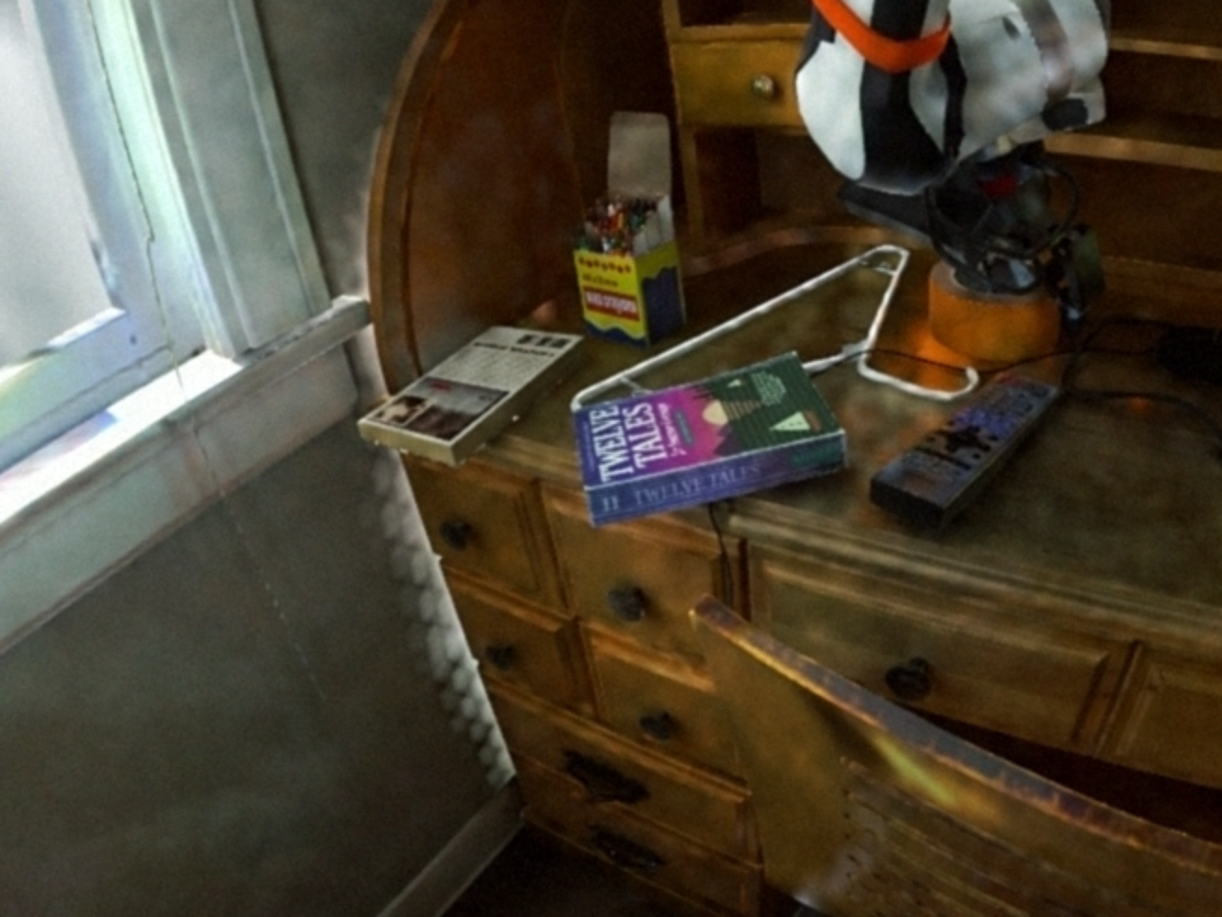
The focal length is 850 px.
(1) Which one is more distant from the lens: the crayon box at (651,276) or the wooden furniture at (951,811)?
Solution: The crayon box
(2) Longest visible extent of the book at (793,441)? [m]
Solution: Around 0.167 meters
